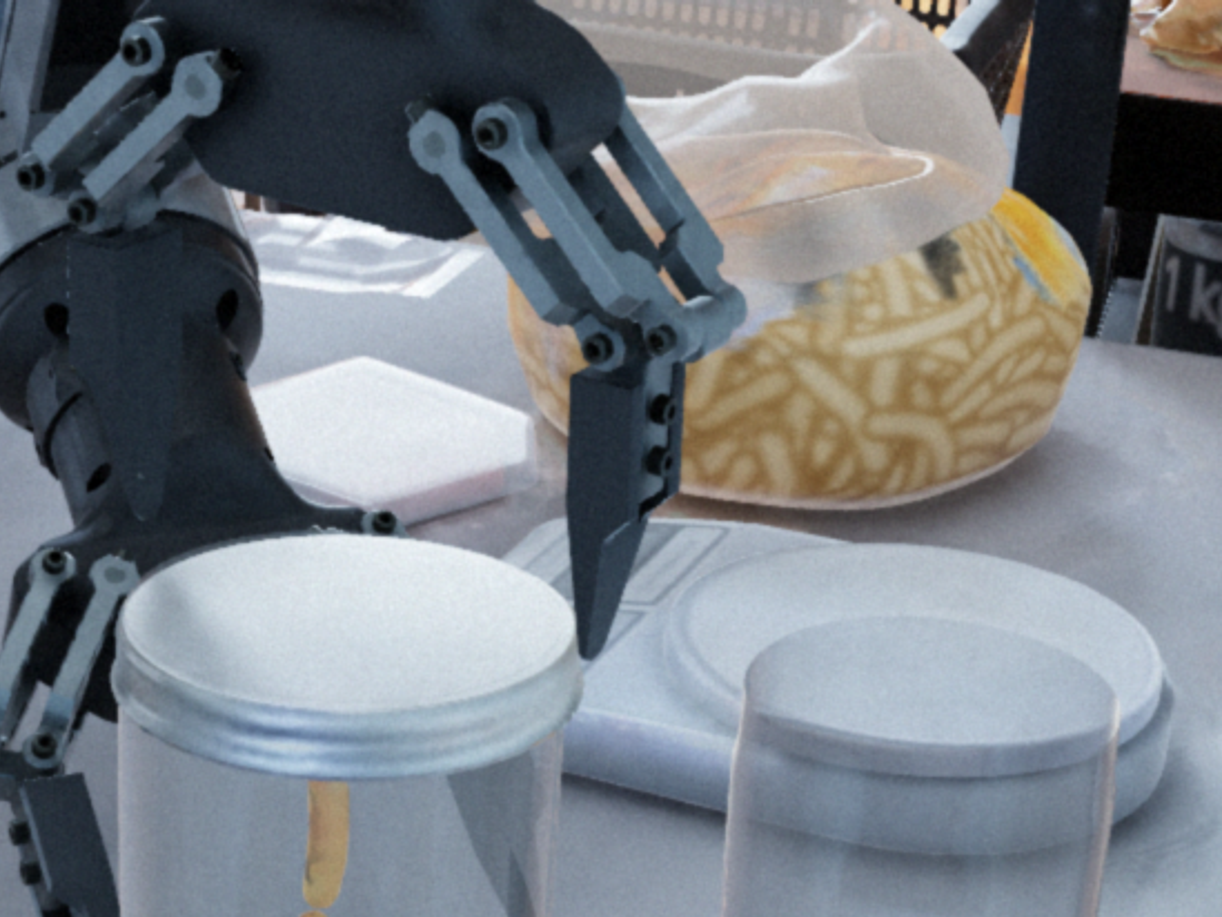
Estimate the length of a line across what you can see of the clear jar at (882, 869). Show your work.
Physical span ≈ 8.6 cm
Opposite edges: (726, 847), (1099, 900)
Apparent span = √((1099 - 726)² + (900 - 847)²) = 377 px
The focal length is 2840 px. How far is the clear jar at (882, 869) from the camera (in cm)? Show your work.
Distance = focal length × physical span / apparent span = 2840 × 8.6 / 377 = 64.8 cm
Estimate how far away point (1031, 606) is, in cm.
85.3
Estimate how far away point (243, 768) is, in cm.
53.3
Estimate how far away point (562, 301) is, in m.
0.493
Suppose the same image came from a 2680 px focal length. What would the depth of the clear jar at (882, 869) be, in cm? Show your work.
Distance = focal length × physical span / apparent span = 2680 × 8.6 / 377 = 61.1 cm
